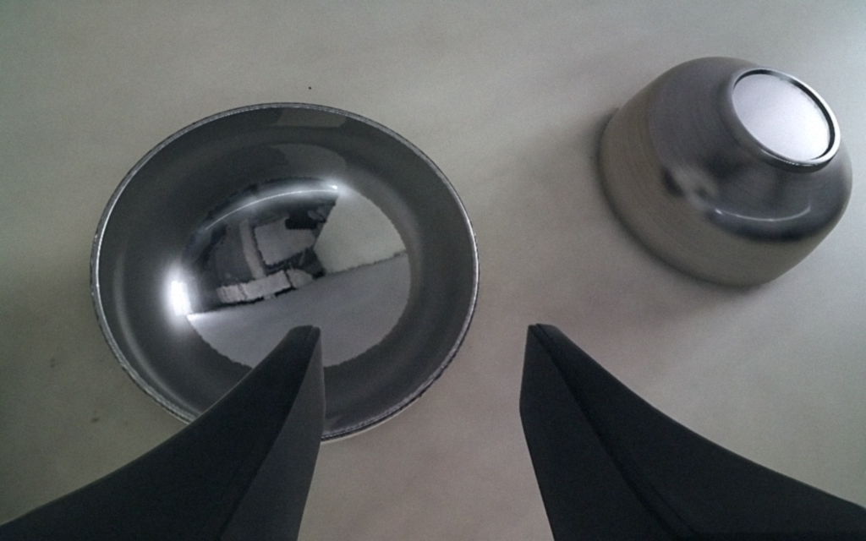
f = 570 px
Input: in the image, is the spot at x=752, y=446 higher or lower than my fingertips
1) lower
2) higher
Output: 1
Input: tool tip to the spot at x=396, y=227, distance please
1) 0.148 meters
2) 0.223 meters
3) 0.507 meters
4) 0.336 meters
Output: 1
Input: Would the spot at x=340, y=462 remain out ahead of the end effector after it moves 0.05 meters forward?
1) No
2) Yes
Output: 2
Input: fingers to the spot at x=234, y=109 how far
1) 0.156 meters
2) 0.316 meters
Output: 1
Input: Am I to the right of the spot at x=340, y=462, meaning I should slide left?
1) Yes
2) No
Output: 1
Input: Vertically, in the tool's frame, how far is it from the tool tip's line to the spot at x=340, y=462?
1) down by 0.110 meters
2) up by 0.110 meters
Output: 1
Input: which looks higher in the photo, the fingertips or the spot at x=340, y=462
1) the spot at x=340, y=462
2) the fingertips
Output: 2
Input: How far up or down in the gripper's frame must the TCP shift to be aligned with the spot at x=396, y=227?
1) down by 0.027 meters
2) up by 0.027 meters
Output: 1
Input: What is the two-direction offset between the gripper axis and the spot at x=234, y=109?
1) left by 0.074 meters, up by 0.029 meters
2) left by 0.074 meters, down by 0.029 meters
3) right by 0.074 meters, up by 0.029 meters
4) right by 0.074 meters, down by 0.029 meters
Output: 1
